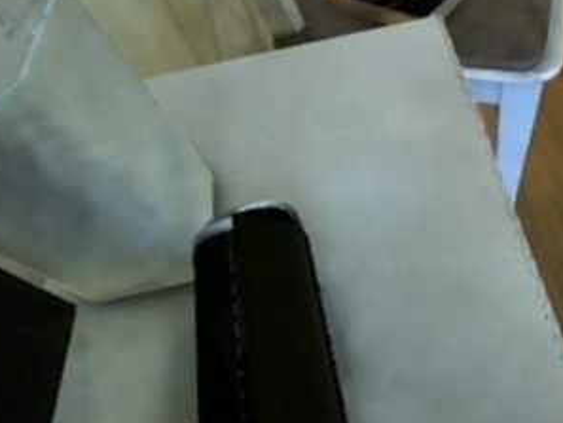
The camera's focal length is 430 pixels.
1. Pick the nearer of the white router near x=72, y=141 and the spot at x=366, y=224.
The white router near x=72, y=141
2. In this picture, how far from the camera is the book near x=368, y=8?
627 millimetres
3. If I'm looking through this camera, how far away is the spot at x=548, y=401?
228 millimetres
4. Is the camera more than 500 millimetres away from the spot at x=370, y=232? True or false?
False
